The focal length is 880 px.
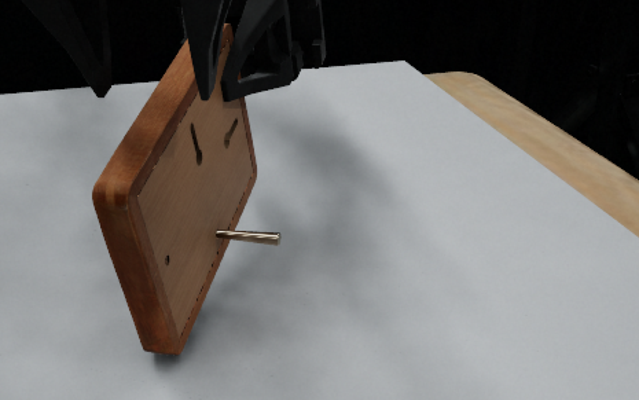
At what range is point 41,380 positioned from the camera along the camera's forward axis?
0.47 metres

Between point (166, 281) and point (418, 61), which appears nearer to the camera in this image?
point (166, 281)

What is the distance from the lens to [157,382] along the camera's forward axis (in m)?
0.47

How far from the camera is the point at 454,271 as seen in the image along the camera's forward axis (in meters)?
0.59

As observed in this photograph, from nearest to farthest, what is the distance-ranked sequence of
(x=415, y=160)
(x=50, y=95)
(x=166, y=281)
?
1. (x=166, y=281)
2. (x=415, y=160)
3. (x=50, y=95)

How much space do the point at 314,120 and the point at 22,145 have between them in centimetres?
26.8

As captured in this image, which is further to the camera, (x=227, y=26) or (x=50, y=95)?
(x=50, y=95)

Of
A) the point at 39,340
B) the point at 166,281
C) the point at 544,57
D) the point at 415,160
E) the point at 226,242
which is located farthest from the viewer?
the point at 544,57

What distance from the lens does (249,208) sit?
2.188 feet

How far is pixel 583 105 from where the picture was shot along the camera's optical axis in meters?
1.83

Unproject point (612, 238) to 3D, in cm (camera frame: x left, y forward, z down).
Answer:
(-20.9, 63.1, 2.8)

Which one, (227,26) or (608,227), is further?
(608,227)

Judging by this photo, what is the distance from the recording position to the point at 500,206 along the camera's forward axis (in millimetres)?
675

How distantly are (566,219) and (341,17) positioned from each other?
3.794ft

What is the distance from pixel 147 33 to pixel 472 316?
4.211 ft

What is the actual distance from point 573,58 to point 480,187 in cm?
134.8

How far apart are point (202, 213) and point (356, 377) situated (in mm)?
129

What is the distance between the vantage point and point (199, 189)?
0.50 m

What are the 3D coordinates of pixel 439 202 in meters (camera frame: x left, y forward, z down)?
(-0.092, 0.680, 0.002)

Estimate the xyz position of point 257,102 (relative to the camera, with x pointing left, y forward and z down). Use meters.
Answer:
(0.062, 0.881, -0.098)

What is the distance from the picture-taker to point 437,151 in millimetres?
771

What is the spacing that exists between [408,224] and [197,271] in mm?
197

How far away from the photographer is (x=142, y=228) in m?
0.43
